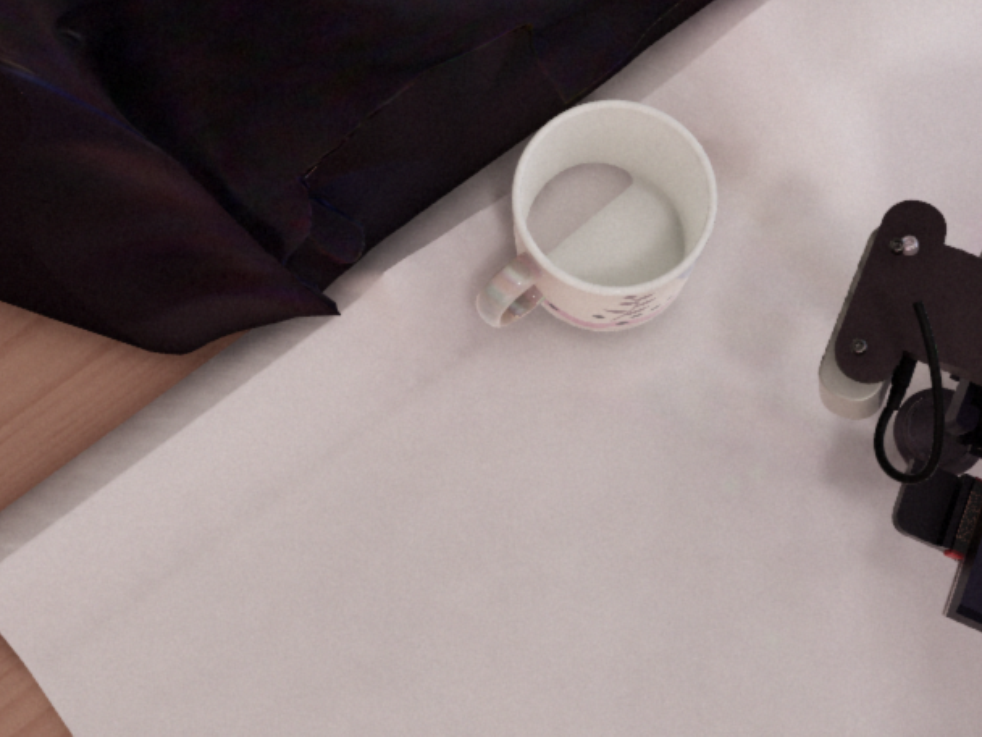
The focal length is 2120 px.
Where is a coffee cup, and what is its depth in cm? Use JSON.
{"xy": [606, 252], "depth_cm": 94.1}
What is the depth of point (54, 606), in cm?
90.6
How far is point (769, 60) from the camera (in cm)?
94.2
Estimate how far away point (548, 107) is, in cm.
95.2
